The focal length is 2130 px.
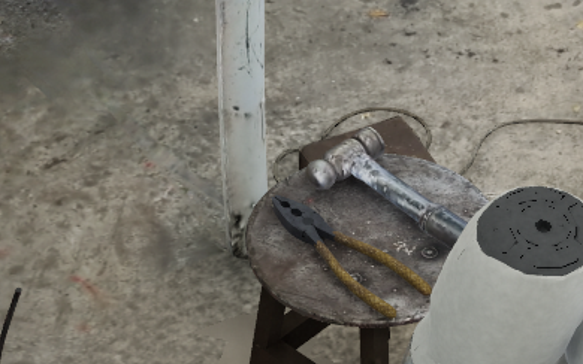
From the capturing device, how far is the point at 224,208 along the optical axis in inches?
92.38

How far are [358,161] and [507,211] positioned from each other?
2.591 feet

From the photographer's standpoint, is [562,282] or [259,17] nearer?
[562,282]

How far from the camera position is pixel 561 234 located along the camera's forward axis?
122.7 cm

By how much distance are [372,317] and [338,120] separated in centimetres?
68.5

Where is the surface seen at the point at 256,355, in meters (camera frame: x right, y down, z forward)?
(-0.034, 0.170, 2.084)

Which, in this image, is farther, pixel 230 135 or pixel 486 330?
pixel 230 135

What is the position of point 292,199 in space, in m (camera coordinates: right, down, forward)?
(0.001, 0.016, 2.030)

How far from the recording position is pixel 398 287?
6.342 ft

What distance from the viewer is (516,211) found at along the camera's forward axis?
123.8 centimetres

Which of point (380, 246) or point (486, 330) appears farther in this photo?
point (380, 246)

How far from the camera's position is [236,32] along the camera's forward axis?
2.137 metres

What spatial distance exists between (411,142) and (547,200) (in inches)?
47.19

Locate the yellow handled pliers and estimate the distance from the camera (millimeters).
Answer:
[304, 227], 1978 millimeters

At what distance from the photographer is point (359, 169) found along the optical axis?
6.632ft

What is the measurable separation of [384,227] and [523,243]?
2.544 ft

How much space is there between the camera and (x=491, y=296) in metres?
1.226

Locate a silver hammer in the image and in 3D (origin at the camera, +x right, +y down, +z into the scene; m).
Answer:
(356,155), at (0.062, -0.025, 2.028)

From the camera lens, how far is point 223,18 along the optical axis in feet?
6.994
